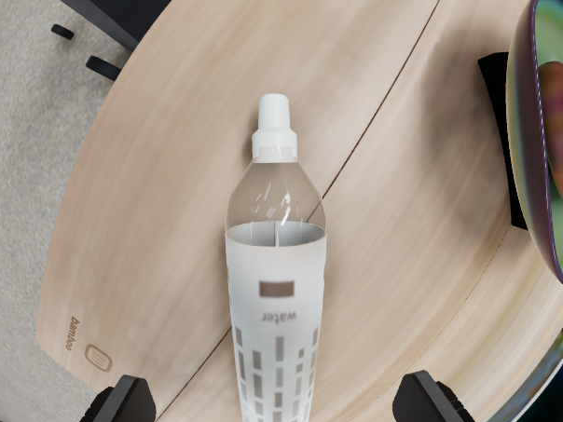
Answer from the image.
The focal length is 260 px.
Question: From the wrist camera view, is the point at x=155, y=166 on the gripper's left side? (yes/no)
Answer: Yes.

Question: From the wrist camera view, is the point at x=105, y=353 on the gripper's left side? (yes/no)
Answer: Yes.

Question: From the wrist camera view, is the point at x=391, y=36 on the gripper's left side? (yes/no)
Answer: No.

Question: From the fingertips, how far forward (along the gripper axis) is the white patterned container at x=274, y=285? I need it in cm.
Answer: 3.6 cm along the approach axis.

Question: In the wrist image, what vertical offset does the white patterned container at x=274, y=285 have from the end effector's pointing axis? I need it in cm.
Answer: Roughly 2.5 cm up.

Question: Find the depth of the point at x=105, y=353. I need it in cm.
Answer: Somewhere near 17.3 cm.

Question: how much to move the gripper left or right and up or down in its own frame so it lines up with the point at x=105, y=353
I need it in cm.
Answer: You'd move 13.9 cm left and 7.6 cm down.

